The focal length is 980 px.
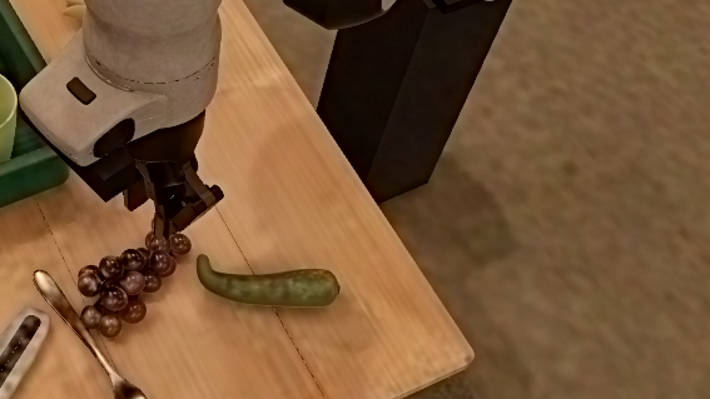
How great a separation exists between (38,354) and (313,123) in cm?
36.6

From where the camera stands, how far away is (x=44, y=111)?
1.964 feet

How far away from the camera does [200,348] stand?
844mm

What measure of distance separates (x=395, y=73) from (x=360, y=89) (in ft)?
0.327

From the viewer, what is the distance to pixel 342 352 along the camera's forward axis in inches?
34.25

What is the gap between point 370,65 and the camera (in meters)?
1.294

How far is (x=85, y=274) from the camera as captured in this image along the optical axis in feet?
2.699

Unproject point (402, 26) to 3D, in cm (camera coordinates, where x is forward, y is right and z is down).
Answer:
(119.7, 5.6, -20.8)

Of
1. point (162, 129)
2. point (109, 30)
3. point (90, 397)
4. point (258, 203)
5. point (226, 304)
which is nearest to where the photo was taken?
point (109, 30)

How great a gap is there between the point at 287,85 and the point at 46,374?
397mm

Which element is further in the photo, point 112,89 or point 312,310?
point 312,310

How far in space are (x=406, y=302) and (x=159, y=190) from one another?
289mm

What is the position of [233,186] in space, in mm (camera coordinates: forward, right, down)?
(945, -118, -12)

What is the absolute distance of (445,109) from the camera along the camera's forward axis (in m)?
1.374

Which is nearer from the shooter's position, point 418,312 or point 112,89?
point 112,89

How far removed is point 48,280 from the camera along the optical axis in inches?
33.27

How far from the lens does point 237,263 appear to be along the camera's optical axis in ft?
2.947
